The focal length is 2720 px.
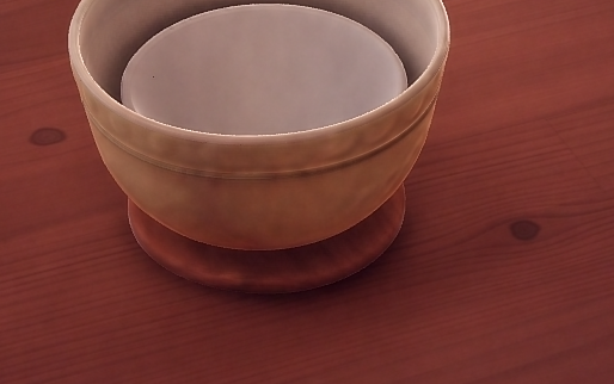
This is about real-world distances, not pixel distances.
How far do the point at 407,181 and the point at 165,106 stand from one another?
0.08m

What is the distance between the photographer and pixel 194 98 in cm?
86.5

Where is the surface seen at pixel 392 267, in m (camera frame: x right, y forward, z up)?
(0.026, 0.842, -0.023)

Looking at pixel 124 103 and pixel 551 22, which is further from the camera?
pixel 551 22

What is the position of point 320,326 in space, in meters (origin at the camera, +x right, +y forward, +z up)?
(0.004, 0.820, -0.040)

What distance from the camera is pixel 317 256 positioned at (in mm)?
837

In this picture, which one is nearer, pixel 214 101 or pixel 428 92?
pixel 428 92

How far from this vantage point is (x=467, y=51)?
935 mm

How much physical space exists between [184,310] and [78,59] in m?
0.08

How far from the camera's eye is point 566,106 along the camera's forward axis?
908 mm

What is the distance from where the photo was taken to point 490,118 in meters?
0.90

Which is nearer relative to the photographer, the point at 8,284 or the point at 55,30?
the point at 8,284

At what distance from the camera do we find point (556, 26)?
3.105 feet

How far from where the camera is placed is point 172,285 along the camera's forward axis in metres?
0.84

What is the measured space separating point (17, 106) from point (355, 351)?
0.556 feet

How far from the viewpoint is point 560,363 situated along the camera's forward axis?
0.81 m

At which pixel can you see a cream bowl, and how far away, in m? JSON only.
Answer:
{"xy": [312, 185], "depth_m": 0.795}

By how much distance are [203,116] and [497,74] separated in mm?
114
